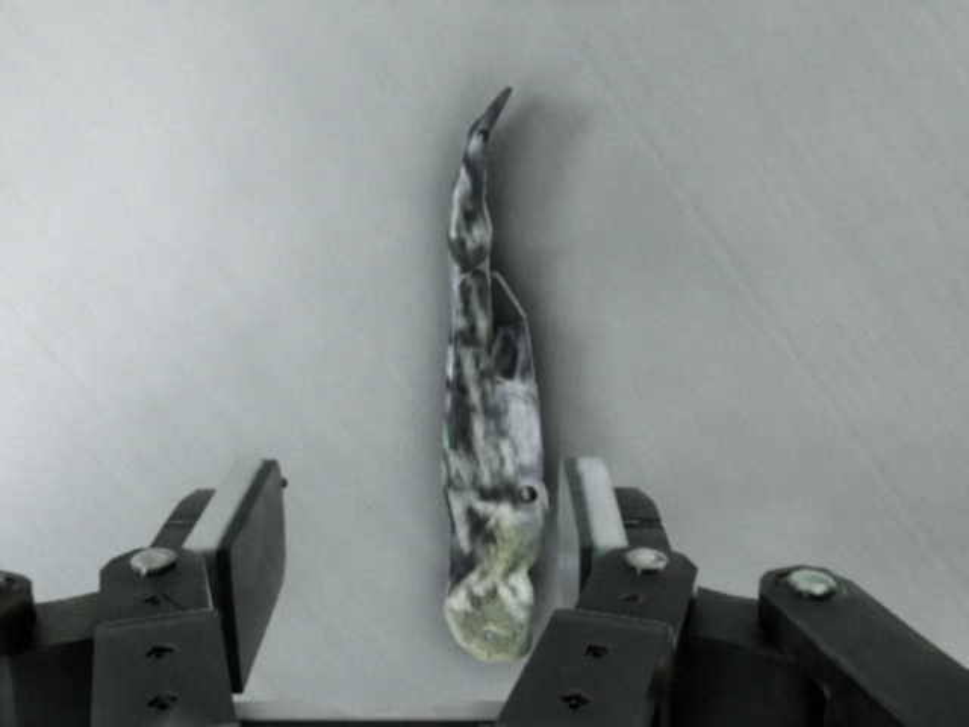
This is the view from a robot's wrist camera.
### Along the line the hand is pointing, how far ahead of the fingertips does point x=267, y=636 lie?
Roughly 0.056 meters

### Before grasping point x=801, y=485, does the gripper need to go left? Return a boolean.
False

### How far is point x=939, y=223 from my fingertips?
Roughly 0.118 meters

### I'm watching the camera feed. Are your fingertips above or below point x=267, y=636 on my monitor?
Above

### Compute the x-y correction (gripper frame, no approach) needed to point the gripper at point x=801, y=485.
Right by 0.077 meters; down by 0.017 meters

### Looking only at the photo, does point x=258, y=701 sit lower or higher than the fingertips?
Lower

